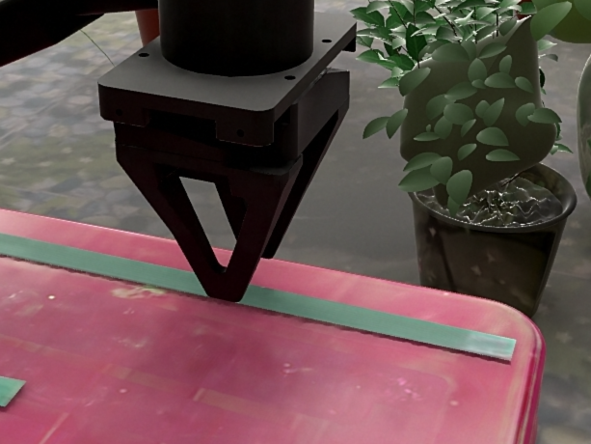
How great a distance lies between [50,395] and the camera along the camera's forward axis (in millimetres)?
405

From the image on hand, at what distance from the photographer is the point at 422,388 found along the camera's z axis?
408mm

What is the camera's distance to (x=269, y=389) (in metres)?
0.41

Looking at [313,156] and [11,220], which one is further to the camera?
[11,220]

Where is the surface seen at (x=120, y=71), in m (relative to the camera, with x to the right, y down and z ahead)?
(-0.061, -0.053, 0.382)

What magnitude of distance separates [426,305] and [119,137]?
5.92 inches

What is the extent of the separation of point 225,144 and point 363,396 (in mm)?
108

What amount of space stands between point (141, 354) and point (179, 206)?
0.06 metres

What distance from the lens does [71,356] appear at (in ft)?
1.40

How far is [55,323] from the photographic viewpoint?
17.50 inches

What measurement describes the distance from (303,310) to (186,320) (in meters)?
0.05

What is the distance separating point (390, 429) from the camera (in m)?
0.39

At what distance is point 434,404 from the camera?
0.40m

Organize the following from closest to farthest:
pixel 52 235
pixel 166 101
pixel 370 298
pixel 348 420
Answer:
pixel 166 101 < pixel 348 420 < pixel 370 298 < pixel 52 235

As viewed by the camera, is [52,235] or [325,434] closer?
[325,434]

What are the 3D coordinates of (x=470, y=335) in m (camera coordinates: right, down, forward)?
(0.072, 0.046, 0.436)

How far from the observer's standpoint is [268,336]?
0.44 m

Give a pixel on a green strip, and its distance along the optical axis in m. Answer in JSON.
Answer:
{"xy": [77, 260], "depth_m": 0.485}
